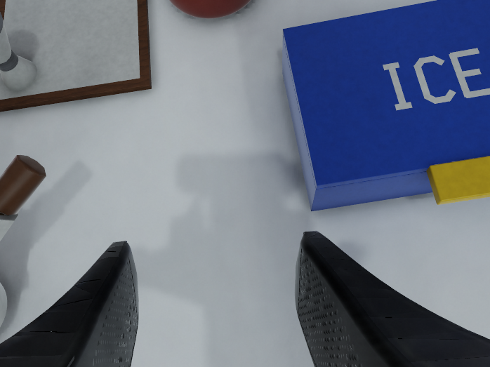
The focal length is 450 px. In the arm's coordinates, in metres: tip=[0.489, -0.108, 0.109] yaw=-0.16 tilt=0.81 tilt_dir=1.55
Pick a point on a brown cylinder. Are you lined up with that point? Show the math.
Brown cylinder: pixel (22, 177)
Spot straight below the gripper: (254, 317)
Gap right in the image ≈ -0.117 m
Gap up in the image ≈ 0.074 m
Image right, in the arm's axes = (cos(yaw), sin(yaw)) = (cos(-0.16), sin(-0.16)) = (0.987, -0.159)
Image up, in the arm's axes = (-sin(yaw), cos(yaw)) = (0.159, 0.987)
Move = gap right × image right + gap up × image up = -0.117 × (0.987, -0.159) + 0.074 × (0.159, 0.987) = (-0.104, 0.092) m
Goal = tip + move = (0.489, -0.108) + (-0.104, 0.092) = (0.385, -0.016) m
Length of the move = √((-0.104)² + 0.092²) = 0.139 m
Lined up (within 0.02 m)? 0.139 ≥ 0.02, so no
